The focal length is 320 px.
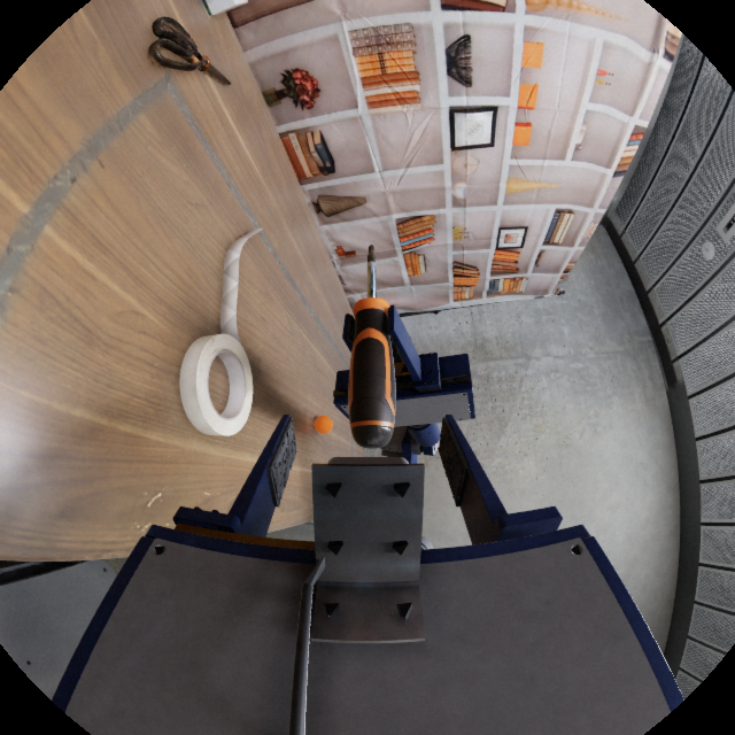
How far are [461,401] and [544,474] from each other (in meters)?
1.087

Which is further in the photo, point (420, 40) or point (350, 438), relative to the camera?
point (350, 438)

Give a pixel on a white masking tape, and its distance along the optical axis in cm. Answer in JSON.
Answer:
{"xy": [210, 347], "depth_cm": 30.8}

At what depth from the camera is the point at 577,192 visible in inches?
24.80

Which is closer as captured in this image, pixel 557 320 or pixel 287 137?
pixel 287 137

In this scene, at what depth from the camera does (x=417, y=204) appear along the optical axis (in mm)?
736

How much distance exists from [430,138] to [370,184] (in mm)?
188

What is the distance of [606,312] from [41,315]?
1.884m

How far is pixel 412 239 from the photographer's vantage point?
87.5cm

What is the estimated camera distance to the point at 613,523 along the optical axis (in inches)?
38.08

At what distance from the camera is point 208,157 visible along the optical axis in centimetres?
31.3

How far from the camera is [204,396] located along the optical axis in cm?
29.2

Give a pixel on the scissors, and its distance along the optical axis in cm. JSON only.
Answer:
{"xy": [193, 60], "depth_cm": 21.9}

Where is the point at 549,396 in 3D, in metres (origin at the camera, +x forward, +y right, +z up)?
(1.225, 0.796, -0.128)

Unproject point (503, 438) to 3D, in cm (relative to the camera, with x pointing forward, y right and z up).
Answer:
(120.3, 56.1, -29.1)

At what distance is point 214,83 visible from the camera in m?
0.286

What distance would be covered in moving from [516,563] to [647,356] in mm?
1775

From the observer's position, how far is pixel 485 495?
0.379 feet
